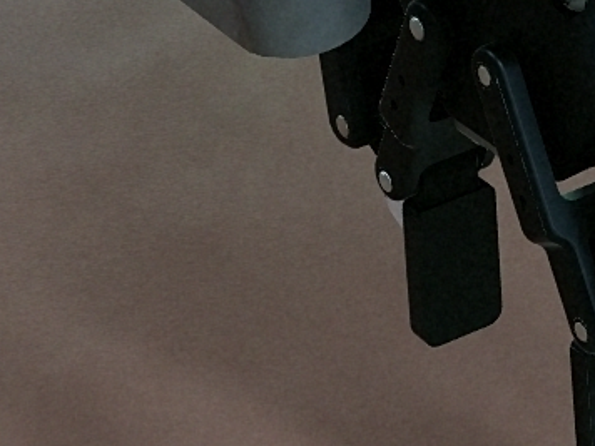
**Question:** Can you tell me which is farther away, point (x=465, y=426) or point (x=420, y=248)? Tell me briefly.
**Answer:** The more distant is point (x=465, y=426).

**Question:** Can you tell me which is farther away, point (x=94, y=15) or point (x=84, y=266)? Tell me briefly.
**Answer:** The more distant is point (x=94, y=15).

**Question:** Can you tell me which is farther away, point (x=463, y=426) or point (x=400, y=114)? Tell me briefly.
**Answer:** The more distant is point (x=463, y=426).

